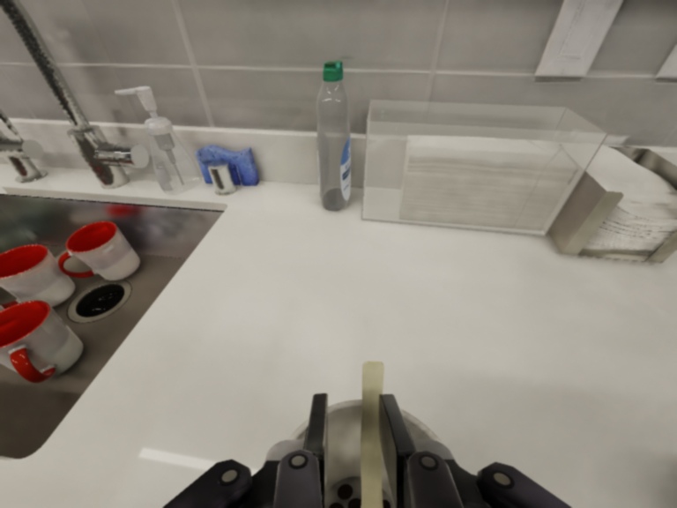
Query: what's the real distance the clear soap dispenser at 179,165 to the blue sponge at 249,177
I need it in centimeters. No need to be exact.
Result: 13 centimetres
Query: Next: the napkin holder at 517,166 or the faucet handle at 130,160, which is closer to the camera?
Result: The napkin holder
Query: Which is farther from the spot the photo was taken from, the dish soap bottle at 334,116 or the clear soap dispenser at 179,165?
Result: The clear soap dispenser
